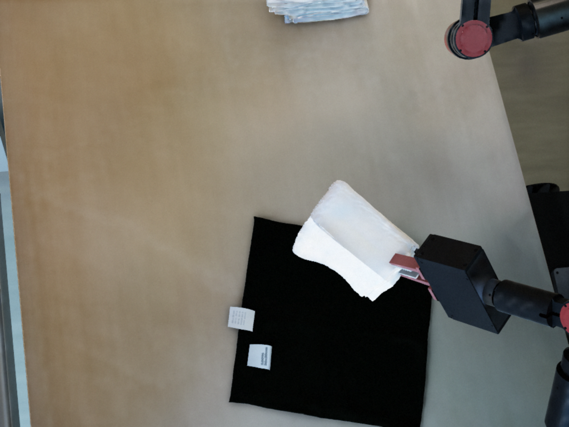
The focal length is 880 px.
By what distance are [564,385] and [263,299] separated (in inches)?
20.05

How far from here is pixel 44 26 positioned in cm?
155.0

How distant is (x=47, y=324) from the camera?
1.383 metres

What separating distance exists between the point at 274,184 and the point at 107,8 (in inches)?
17.34

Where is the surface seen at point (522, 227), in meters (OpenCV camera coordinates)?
(0.429, 0.025, 1.589)

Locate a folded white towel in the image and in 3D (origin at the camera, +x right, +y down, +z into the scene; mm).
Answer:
(355,231), at (106, 26, 1307)

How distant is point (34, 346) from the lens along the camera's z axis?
1.369 meters

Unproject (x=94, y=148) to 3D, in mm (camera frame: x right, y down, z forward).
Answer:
(-322, -110, 1492)

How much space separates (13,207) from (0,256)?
102 mm

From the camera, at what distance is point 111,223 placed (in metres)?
1.455

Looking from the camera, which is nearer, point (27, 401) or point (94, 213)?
point (94, 213)

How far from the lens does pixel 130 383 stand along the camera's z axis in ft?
4.516

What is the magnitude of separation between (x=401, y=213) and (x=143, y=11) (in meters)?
0.590

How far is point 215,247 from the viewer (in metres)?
1.474

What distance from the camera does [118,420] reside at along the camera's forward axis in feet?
4.447

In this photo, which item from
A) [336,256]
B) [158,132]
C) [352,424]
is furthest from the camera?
[158,132]

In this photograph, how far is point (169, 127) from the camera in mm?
1529

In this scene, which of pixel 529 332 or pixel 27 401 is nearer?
pixel 529 332
